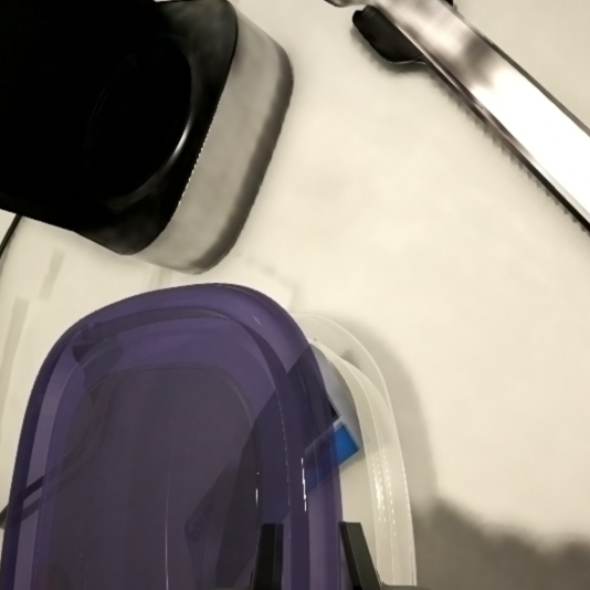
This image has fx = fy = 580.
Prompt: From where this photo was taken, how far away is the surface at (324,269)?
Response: Approximately 10.7 inches

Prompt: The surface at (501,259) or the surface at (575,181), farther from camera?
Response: The surface at (501,259)

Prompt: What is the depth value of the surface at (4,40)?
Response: Approximately 12.1 inches

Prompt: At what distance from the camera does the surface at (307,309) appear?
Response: Approximately 10.7 inches

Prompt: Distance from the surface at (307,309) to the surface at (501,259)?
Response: Approximately 3.6 inches

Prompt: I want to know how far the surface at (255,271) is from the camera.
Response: Approximately 11.7 inches

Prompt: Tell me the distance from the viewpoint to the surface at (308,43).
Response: Approximately 12.1 inches

